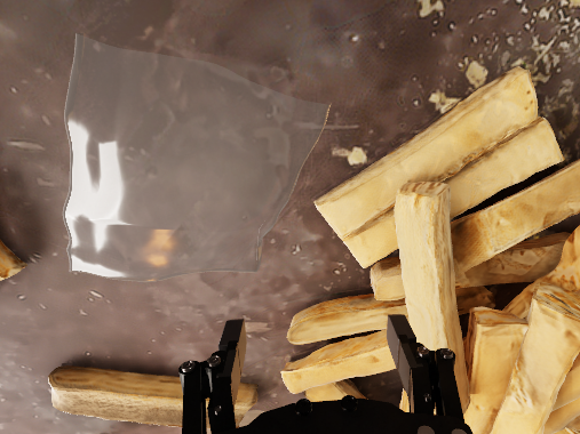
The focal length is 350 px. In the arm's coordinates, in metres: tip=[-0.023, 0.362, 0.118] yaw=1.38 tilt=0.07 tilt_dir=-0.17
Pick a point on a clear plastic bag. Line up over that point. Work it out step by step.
Clear plastic bag: at (193, 144)
Where the gripper would land: (308, 218)
Gap right in the image: about -0.074 m
Gap up in the image: about 0.073 m
Image right, in the arm's axes = (cos(yaw), sin(yaw)) = (cos(1.38), sin(1.38)) = (0.190, 0.982)
Image up, in the arm's axes = (-sin(yaw), cos(yaw)) = (-0.982, 0.190)
Move = gap right * image right + gap up * image up = -0.074 * (0.190, 0.982) + 0.073 * (-0.982, 0.190) = (-0.086, -0.059) m
Goal = tip + move = (-0.023, 0.362) + (-0.086, -0.059) = (-0.109, 0.303) m
Length of the move = sqrt((-0.086)^2 + (-0.059)^2) = 0.104 m
Lined up before moving (within 0.02 m)? 0.104 >= 0.02, so no
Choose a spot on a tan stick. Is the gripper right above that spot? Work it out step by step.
Tan stick: at (113, 404)
Where the gripper would land: (308, 218)
Gap right in the image: about -0.180 m
Gap up in the image: about -0.179 m
Image right, in the arm's axes = (cos(yaw), sin(yaw)) = (cos(1.38), sin(1.38)) = (0.190, 0.982)
Image up, in the arm's axes = (-sin(yaw), cos(yaw)) = (-0.982, 0.190)
Move = gap right * image right + gap up * image up = -0.180 * (0.190, 0.982) + (-0.179) * (-0.982, 0.190) = (0.142, -0.211) m
Goal = tip + move = (-0.023, 0.362) + (0.142, -0.211) = (0.119, 0.151) m
Length of the move = sqrt(0.142^2 + (-0.211)^2) = 0.254 m
Lined up (within 0.02 m)? 0.254 >= 0.02, so no
